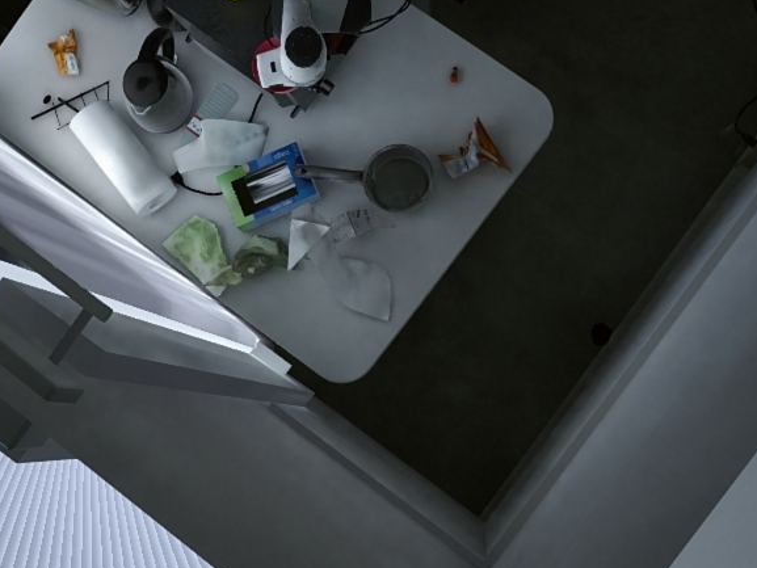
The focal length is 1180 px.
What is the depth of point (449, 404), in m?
3.34
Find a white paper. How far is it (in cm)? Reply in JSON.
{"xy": [249, 144], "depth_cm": 273.2}
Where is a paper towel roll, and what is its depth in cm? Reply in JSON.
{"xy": [138, 164], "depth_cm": 269.6}
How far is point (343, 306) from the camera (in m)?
2.68
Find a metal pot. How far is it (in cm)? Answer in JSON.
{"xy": [400, 176], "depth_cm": 266.6}
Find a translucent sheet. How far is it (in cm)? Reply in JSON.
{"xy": [369, 286], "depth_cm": 265.3}
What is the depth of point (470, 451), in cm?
331.9
